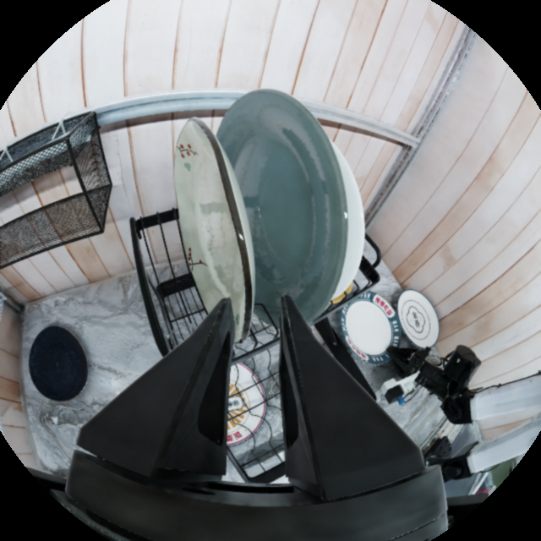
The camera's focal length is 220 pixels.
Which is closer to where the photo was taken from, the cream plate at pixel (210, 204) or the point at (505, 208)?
The cream plate at pixel (210, 204)
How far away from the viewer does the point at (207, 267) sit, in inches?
9.6 inches
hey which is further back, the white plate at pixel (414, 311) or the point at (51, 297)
The white plate at pixel (414, 311)
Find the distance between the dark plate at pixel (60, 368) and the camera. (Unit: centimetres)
27.3 centimetres
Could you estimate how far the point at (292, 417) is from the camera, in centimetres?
6.9 centimetres
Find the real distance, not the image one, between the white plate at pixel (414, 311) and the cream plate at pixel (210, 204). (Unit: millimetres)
656 millimetres
